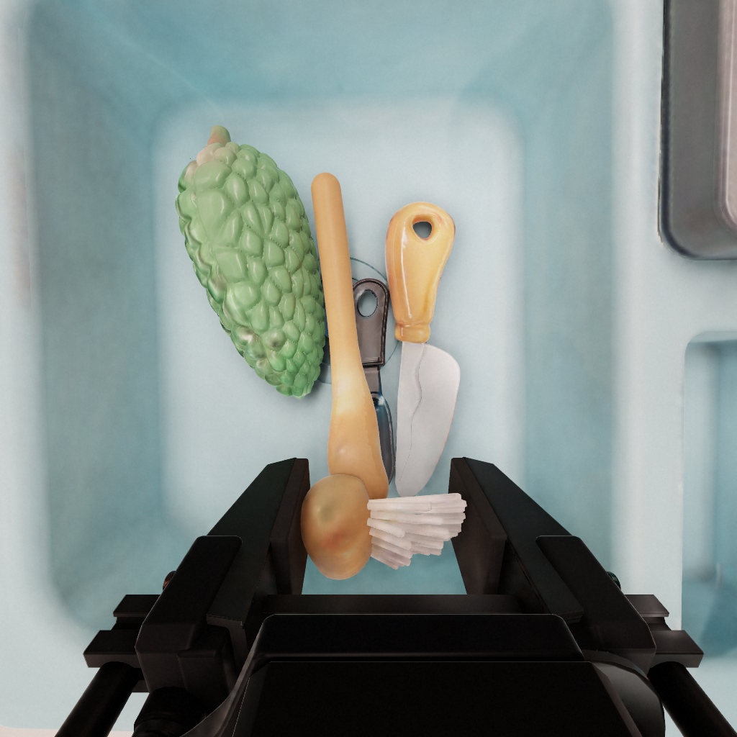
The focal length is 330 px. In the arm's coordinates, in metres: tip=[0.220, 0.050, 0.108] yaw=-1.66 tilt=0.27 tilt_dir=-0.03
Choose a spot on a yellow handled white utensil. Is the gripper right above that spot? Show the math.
Yellow handled white utensil: at (415, 463)
Going straight down, the gripper lands at: (378, 449)
Error right in the picture ≈ 0.018 m
Error up in the picture ≈ -0.006 m
Picture right, in the arm's axes = (cos(yaw), sin(yaw)) = (cos(-1.66), sin(-1.66)) = (-0.089, -0.996)
Picture up, in the arm's axes = (-sin(yaw), cos(yaw)) = (0.996, -0.089)
Move = error right × picture right + error up × picture up = 0.018 × (-0.089, -0.996) + (-0.006) × (0.996, -0.089) = (-0.008, -0.017) m
Target = tip + move = (0.220, 0.050) + (-0.008, -0.017) = (0.212, 0.033) m
Distance to move = √((-0.008)² + (-0.017)²) = 0.019 m
Lined up (within 0.02 m)? 0.019 < 0.02, so yes
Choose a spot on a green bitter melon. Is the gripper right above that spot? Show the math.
Green bitter melon: at (260, 283)
Going straight down, the gripper lands at: (378, 449)
Error right in the picture ≈ -0.040 m
Error up in the picture ≈ 0.067 m
Picture right, in the arm's axes = (cos(yaw), sin(yaw)) = (cos(-1.66), sin(-1.66)) = (-0.089, -0.996)
Picture up, in the arm's axes = (-sin(yaw), cos(yaw)) = (0.996, -0.089)
Move = error right × picture right + error up × picture up = -0.040 × (-0.089, -0.996) + 0.067 × (0.996, -0.089) = (0.070, 0.034) m
Target = tip + move = (0.220, 0.050) + (0.070, 0.034) = (0.290, 0.084) m
Distance to move = √(0.070² + 0.034²) = 0.078 m
Lined up (within 0.02 m)? 0.078 ≥ 0.02, so no
